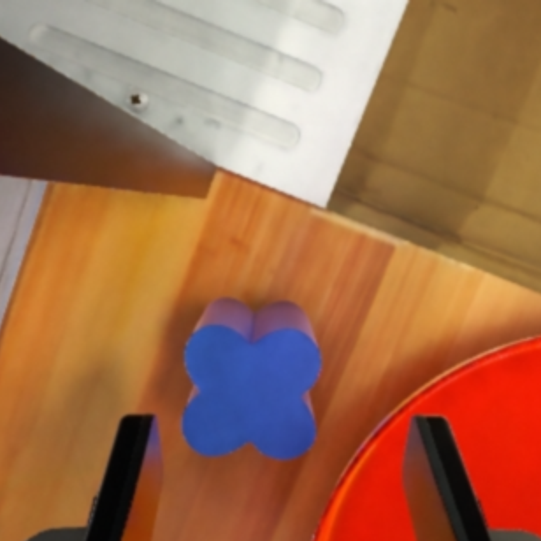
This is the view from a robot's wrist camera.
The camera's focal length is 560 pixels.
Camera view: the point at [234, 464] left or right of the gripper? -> left
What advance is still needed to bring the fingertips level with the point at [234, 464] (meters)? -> 0.037 meters in the pointing direction.
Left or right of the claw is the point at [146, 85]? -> Left, no doubt.
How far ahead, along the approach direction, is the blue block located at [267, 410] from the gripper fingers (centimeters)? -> Around 1.3 centimeters forward.
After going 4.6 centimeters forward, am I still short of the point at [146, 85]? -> Yes
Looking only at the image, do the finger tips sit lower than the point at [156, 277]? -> Yes.
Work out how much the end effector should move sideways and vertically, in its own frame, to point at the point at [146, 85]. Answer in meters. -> You'd move 0.041 meters left and 0.060 meters up.
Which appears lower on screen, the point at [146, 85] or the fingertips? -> The fingertips are lower in the 2D image.
